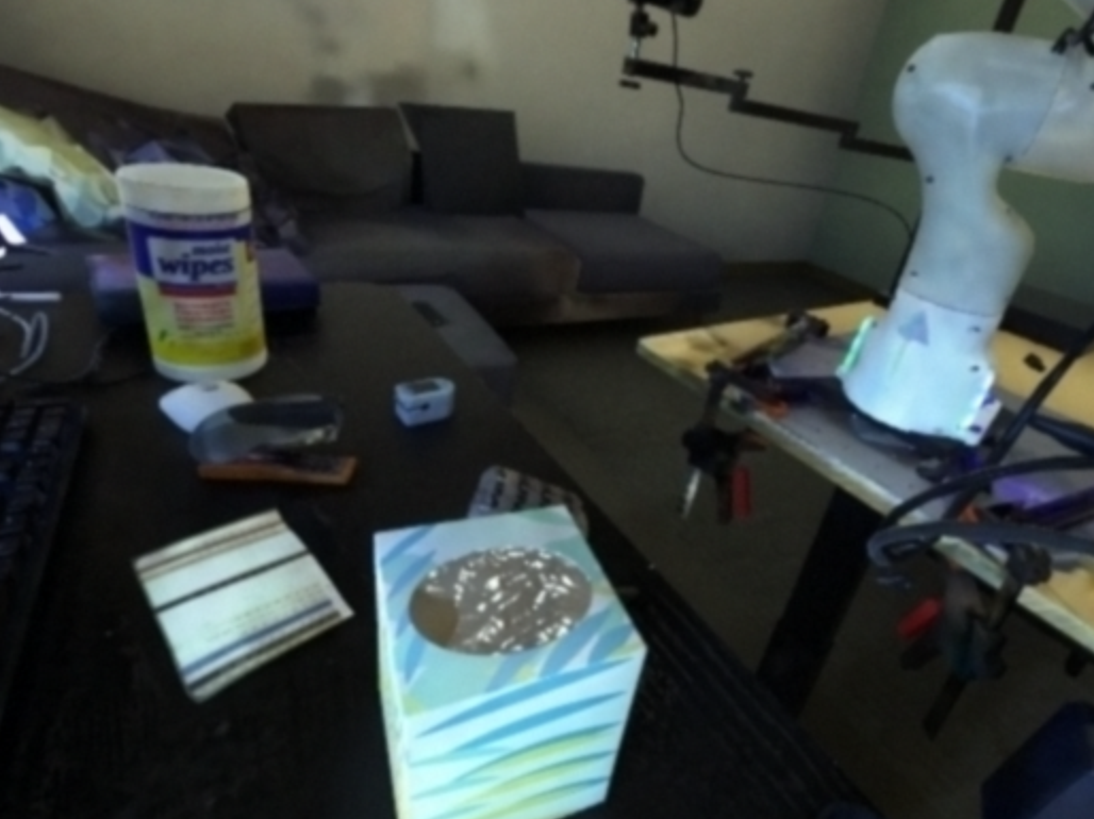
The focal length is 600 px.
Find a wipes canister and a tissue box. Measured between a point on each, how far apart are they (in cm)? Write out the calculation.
Wipes canister: pixel (203, 339), depth ≈ 63.4 cm
Tissue box: pixel (550, 705), depth ≈ 27.9 cm
Difference across the image ≈ 45.4 cm
Depth difference = 63.4 - 27.9 = 35.5 cm
Total distance = sqrt(difference across the image^2 + depth difference^2) = sqrt(45.4^2 + 35.5^2) = 57.6 cm
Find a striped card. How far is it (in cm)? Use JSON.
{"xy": [273, 605], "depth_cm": 41.8}
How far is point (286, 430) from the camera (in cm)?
51.6
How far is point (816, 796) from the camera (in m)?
0.370
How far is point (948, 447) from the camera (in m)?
0.654
